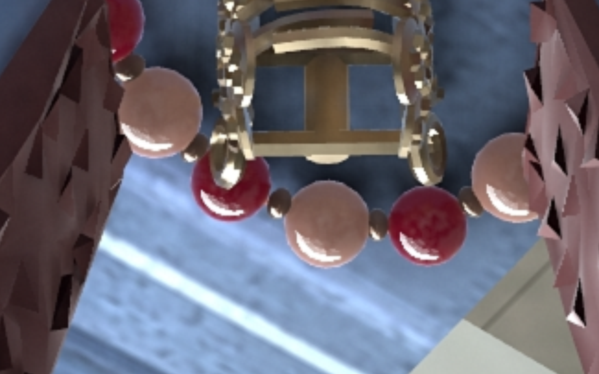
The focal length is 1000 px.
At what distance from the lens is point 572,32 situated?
0.197 ft

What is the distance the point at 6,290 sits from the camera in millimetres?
50

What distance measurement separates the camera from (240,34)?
0.073m

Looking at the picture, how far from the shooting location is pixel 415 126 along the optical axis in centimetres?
7.7

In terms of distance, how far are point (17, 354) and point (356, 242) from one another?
0.046 meters

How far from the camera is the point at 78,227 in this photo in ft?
0.212

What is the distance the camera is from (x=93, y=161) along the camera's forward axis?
0.067 meters

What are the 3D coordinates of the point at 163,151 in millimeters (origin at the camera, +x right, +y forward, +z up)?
(-12, 89, 3)

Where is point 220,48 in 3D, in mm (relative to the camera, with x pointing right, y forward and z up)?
(-6, 78, 11)

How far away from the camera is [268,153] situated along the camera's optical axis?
3.35 inches

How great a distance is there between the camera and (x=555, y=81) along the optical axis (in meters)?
0.064

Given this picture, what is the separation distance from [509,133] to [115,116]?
0.125ft

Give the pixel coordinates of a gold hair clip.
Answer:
(325, 83)

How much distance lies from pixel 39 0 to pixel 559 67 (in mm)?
33

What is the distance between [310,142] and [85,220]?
0.94 inches
